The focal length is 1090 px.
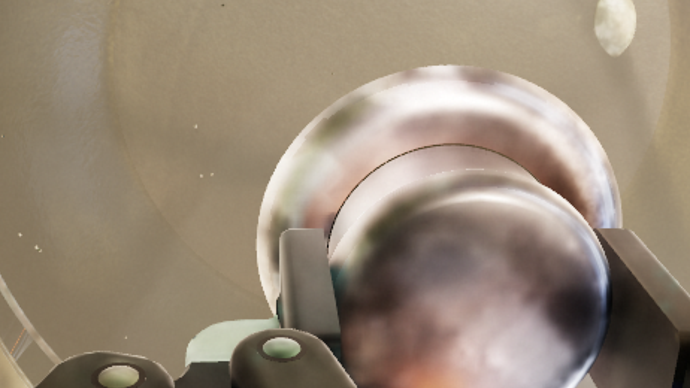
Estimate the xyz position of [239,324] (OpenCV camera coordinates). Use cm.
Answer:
(-1.4, 1.7, 14.0)

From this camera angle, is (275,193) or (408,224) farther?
(275,193)

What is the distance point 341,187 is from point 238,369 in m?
0.057

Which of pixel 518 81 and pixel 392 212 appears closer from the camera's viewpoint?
pixel 392 212

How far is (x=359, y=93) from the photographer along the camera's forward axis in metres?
0.171

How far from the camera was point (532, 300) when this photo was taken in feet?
0.505

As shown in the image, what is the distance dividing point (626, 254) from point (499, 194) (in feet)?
0.075

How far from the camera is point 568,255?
0.503ft

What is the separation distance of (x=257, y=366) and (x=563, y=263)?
2.10 inches

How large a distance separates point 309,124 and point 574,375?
56 millimetres

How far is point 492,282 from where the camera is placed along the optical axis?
0.152 meters

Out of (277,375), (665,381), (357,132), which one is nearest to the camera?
(277,375)

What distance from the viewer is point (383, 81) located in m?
0.171

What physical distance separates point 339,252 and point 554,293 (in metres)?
0.031

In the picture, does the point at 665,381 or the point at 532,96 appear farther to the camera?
the point at 532,96

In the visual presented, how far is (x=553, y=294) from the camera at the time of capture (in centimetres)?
15.4

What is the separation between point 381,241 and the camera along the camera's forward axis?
0.151 metres

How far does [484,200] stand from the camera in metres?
0.150

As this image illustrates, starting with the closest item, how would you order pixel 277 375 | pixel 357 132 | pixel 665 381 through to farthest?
pixel 277 375
pixel 665 381
pixel 357 132

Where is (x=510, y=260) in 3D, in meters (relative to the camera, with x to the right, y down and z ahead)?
(0.023, 0.009, 0.152)

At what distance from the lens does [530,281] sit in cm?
15.3

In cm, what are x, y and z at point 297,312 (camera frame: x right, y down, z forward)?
(-0.6, 1.5, 13.8)

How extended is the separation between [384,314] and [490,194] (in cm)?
2.2
